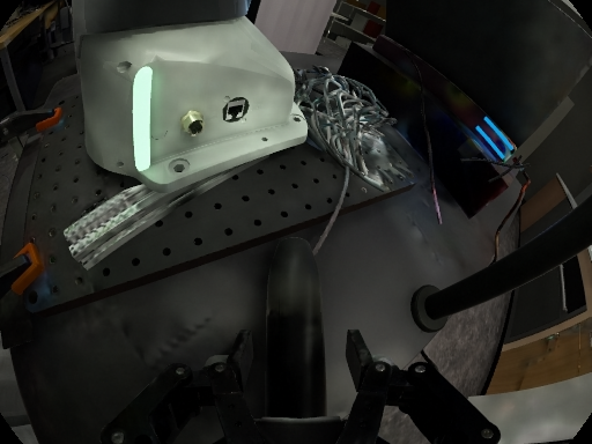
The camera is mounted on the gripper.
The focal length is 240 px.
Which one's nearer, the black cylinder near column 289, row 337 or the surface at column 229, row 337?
That would be the black cylinder near column 289, row 337.
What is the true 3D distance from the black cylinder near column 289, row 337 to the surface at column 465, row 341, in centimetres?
Approximately 160.8 centimeters.
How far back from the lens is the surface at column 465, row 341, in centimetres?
Approximately 112.9 centimeters.
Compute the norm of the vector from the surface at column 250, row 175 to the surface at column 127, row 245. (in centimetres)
Looks like 12.4 centimeters.
